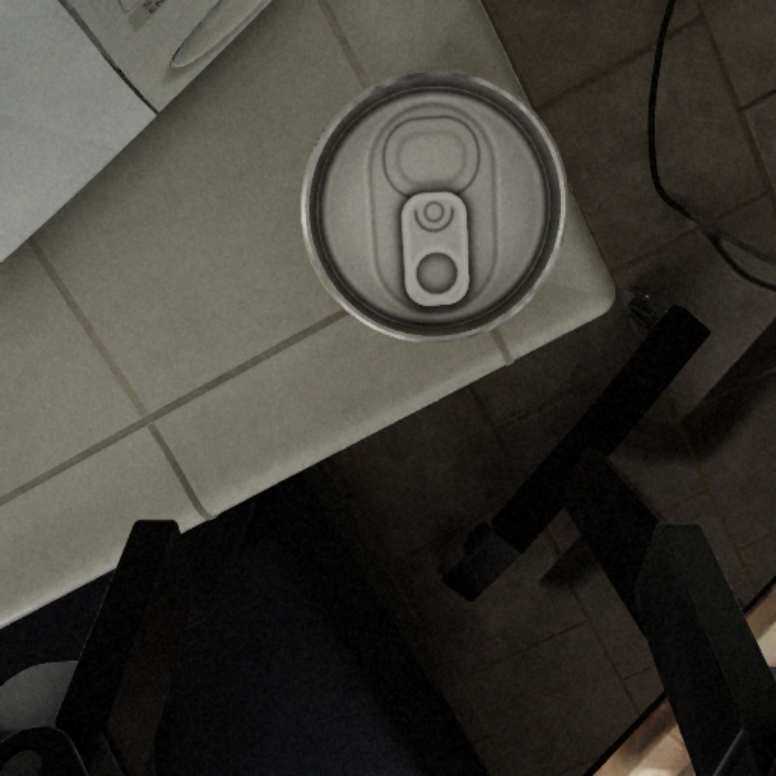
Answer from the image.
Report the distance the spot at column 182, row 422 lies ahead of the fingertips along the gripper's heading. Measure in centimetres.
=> 13.9 centimetres.
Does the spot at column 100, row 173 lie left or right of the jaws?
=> Left.
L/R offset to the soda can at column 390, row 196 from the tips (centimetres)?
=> Left by 0.5 centimetres.
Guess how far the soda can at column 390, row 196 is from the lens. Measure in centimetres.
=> 14.5 centimetres.
